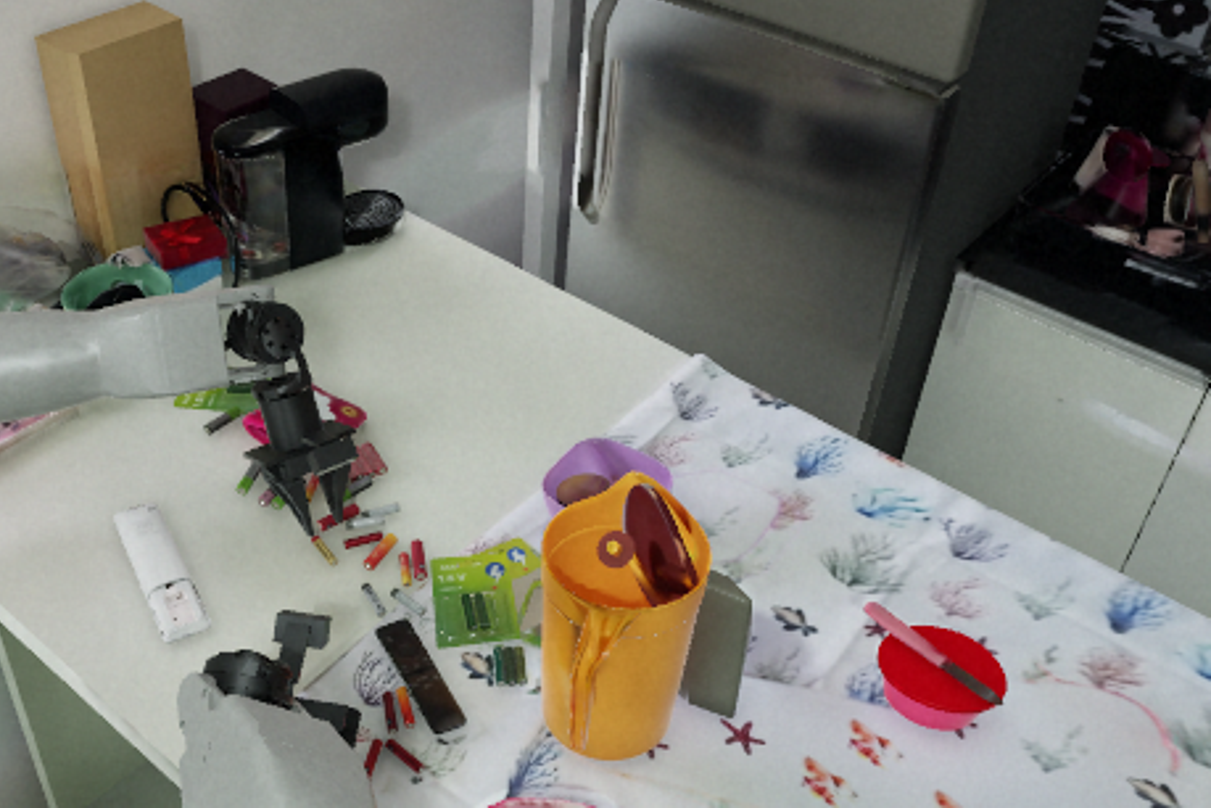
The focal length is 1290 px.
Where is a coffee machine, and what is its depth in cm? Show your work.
Position in the image: (307, 146)
Edges: (311, 76), (358, 247)
Size in the image = √((358 − 311)² + (247 − 76)²) = 177 px
True size ≈ 25.1 cm
Depth = focal length × true size / size in the image = 1290 × 25.1 / 177 = 182.9 cm
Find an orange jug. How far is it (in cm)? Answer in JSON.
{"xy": [626, 534], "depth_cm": 109.0}
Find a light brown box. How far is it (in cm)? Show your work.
Position in the image: (125, 88)
Edges: (58, 146), (195, 117)
Size in the image = √((195 − 58)² + (146 − 117)²) = 140 px
True size ≈ 18.1 cm
Depth = focal length × true size / size in the image = 1290 × 18.1 / 140 = 166.8 cm
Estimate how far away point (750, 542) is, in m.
1.429
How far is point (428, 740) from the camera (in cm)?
120.8
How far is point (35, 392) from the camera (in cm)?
121.2
